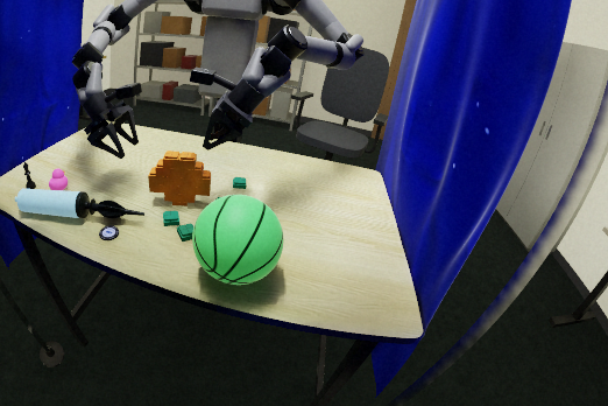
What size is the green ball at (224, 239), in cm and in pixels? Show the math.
Real span ~ 12.9 cm
Opposite edges: (192, 239), (283, 239)
Span in the image = 283 - 192 = 91 px
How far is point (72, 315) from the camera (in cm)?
74.5
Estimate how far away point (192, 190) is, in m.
0.558
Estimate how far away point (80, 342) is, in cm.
77.2
